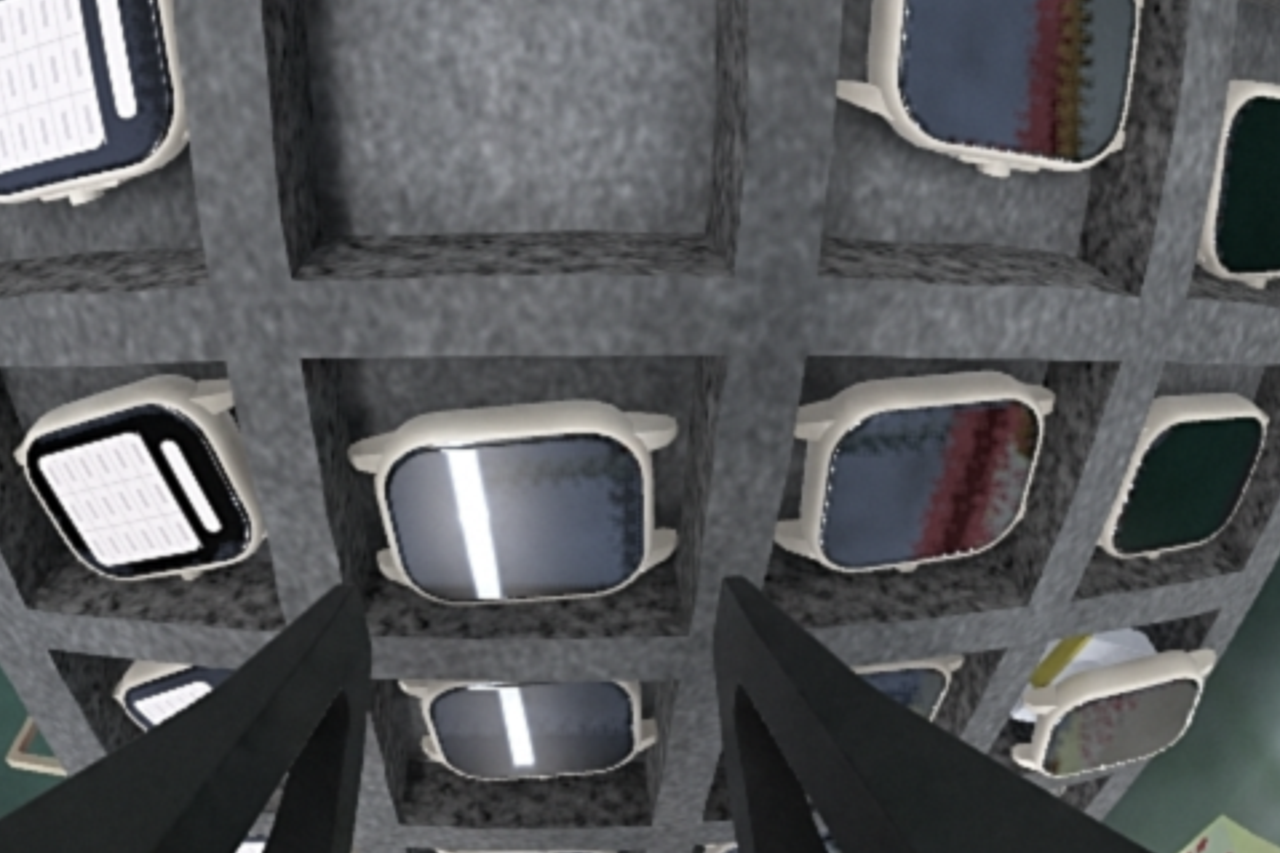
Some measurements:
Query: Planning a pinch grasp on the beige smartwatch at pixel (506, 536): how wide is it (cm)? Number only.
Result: 4.6
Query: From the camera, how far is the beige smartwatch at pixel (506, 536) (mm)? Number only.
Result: 136
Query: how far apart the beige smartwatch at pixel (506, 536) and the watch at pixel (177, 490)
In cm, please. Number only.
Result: 6.0
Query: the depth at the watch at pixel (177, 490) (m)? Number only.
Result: 0.132
